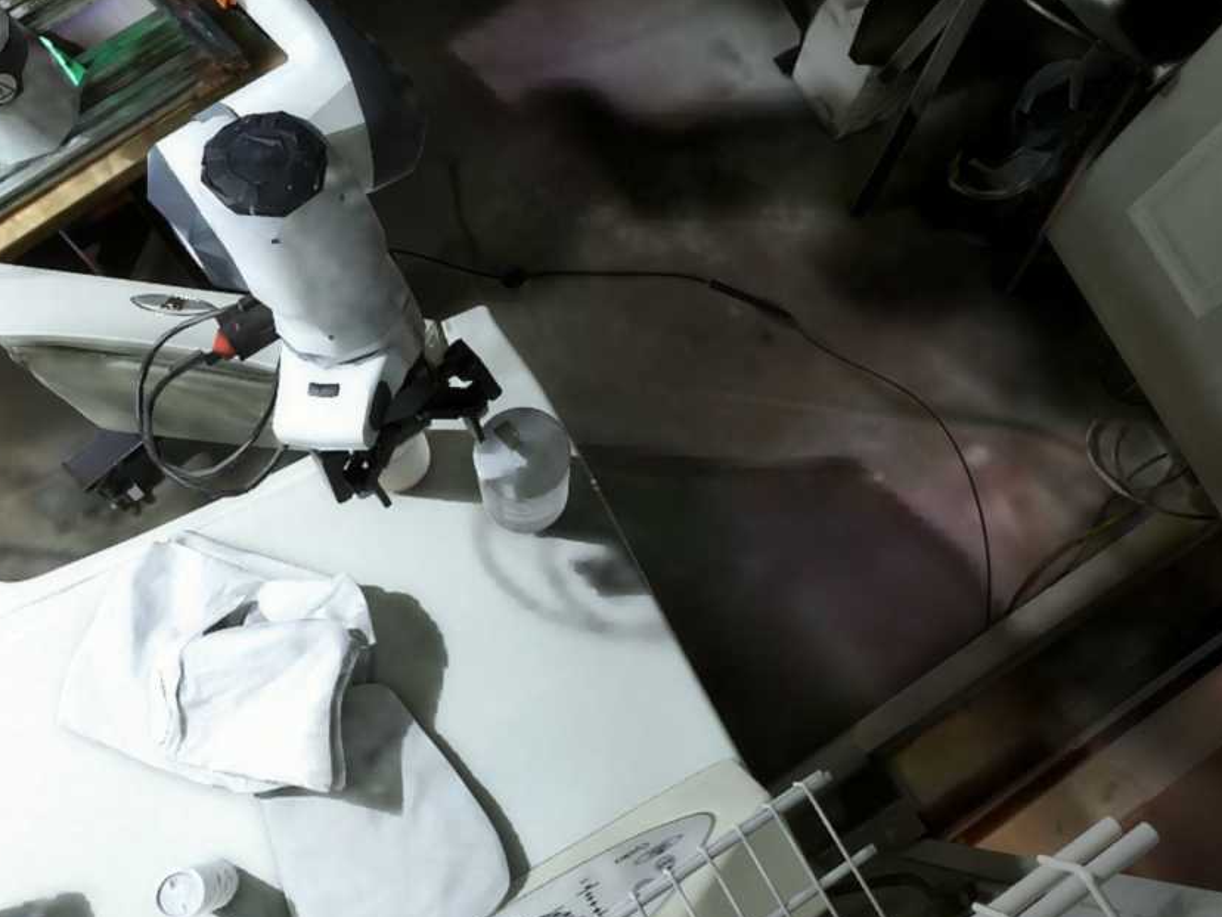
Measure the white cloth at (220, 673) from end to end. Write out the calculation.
Actual size ≈ 20.3 cm
Edges: (192, 780), (252, 552)
Size in the image = √((252 − 192)² + (780 − 552)²) = 236 px
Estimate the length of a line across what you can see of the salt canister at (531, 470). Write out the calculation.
Actual size ≈ 8.0 cm
Edges: (477, 470), (569, 470)
Size in the image = 569 − 477 = 92 px
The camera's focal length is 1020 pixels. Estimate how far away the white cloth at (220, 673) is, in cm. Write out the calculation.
Depth = focal length × actual size ÷ size in the image = 1020 × 20.3 ÷ 236 = 87.7 cm
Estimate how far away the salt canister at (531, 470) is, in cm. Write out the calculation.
Depth = focal length × actual size ÷ size in the image = 1020 × 8.0 ÷ 92 = 88.7 cm
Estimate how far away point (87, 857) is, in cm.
87.2
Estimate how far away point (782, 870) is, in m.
0.83
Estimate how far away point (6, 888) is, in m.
0.86
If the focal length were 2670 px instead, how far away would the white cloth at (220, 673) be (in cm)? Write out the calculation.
Depth = focal length × actual size ÷ size in the image = 2670 × 20.3 ÷ 236 = 229.7 cm
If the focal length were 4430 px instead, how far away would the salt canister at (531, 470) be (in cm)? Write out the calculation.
Depth = focal length × actual size ÷ size in the image = 4430 × 8.0 ÷ 92 = 385.2 cm
